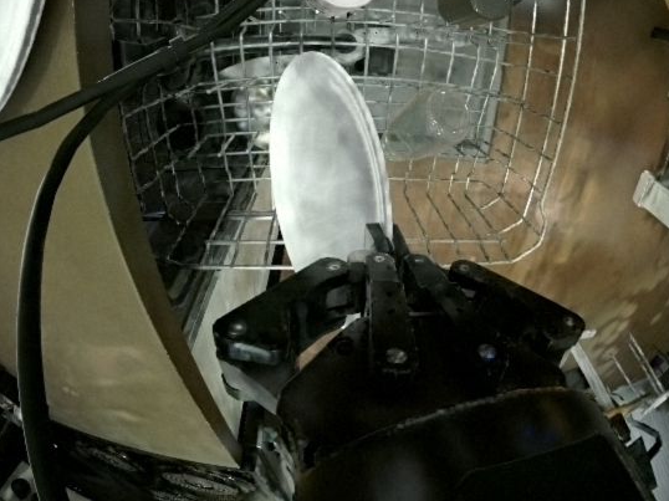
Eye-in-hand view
Compute the depth of point <251, 439> in camera coordinates. 0.55 meters
Work out how far the clear glass container located at <434, 127> is from the camera's viewpoint. 0.31 meters
Give the depth of point <32, 77> relative to the camera. 0.12 meters
Quick one: depth of the white plate located at <331, 111>? 0.20 meters
Depth reading at point <317, 168>? 0.24 meters
point <427, 159> vs point <163, 180>, which is further away point <427, 159>
The dishwasher rack located at <343, 47> — depth? 0.39 meters
